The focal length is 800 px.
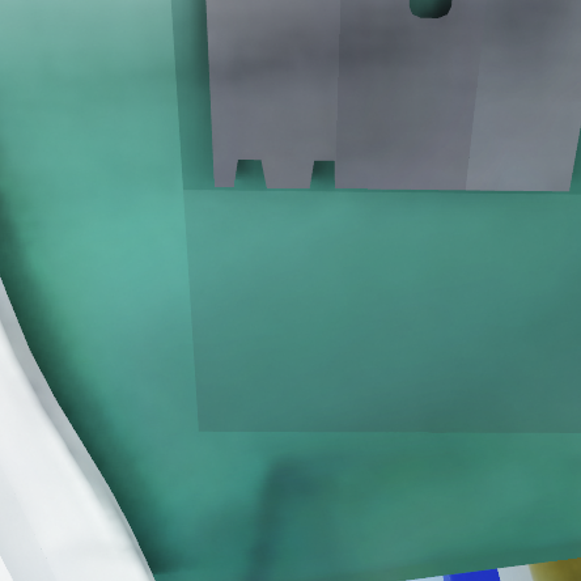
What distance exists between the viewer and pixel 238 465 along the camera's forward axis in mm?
202

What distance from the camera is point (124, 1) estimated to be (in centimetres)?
14.1

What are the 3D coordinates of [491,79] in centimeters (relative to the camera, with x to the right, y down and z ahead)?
(3.7, -3.9, 14.4)

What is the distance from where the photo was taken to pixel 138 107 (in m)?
0.152

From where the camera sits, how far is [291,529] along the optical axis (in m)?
0.213

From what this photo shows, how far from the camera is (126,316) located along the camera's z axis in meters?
0.179

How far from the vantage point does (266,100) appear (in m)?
0.147

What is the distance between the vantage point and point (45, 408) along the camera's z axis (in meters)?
0.178

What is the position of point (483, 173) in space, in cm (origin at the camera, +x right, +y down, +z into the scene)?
(3.8, -2.3, 15.4)

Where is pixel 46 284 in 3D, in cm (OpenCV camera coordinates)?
(-5.2, -0.2, 17.5)

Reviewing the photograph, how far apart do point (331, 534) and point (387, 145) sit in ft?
0.363

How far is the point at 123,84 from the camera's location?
15.0cm

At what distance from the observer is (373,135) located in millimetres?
150
